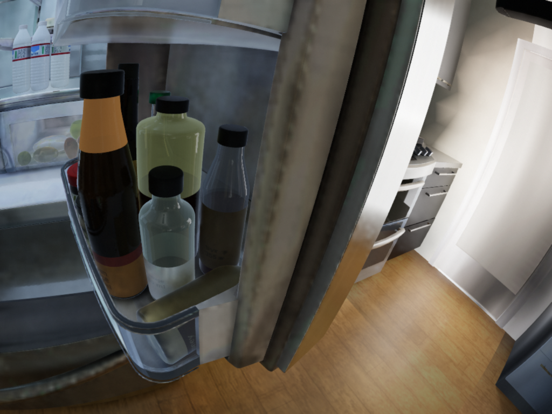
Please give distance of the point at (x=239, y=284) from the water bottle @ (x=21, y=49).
Roughly 34.0 in.
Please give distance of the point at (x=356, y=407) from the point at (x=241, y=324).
Roughly 47.1 in.
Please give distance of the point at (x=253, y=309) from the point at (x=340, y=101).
Roughly 6.1 in.
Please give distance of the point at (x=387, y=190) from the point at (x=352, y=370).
Roughly 51.4 in.
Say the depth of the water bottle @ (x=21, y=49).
Roughly 15.8 in.
